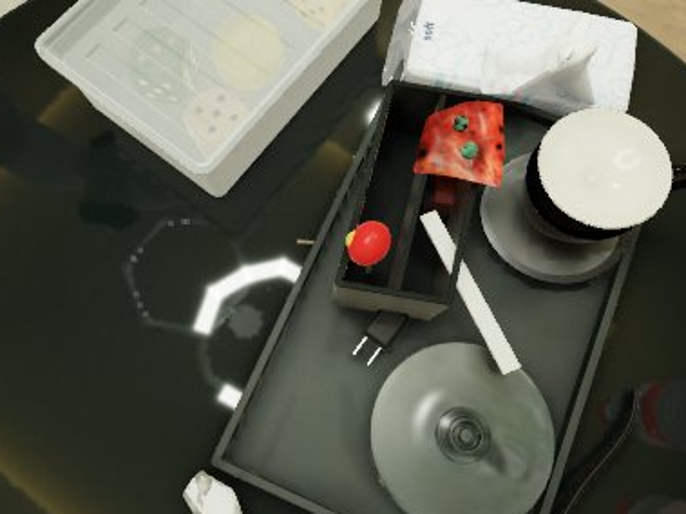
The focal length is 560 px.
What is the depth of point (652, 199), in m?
0.392
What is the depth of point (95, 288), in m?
0.482
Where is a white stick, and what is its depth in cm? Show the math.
Pixel: (476, 301)
Edge pixels: (459, 275), (512, 370)
Size in the image = √((512 - 459)² + (370 - 275)²) = 109 px
Physical size ≈ 7.4 cm
Depth = focal length · physical size / size in the image = 560 · 7.4 / 109 = 38.0 cm
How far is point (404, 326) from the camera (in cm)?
45.2
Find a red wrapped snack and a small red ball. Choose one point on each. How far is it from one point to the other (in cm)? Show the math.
Red wrapped snack: pixel (480, 149), depth ≈ 41.1 cm
Small red ball: pixel (379, 237), depth ≈ 38.2 cm
Difference across the image ≈ 10.2 cm
Depth difference = 41.1 - 38.2 = 2.9 cm
Distance = √(difference across the image² + depth difference²) = √(10.2² + 2.9²) = 10.6 cm
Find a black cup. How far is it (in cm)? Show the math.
Pixel: (607, 180)
Edge pixels: (543, 141), (647, 218)
Size in the image = √((647 - 543)² + (218 - 141)²) = 129 px
Physical size ≈ 8.8 cm
Depth = focal length · physical size / size in the image = 560 · 8.8 / 129 = 38.2 cm
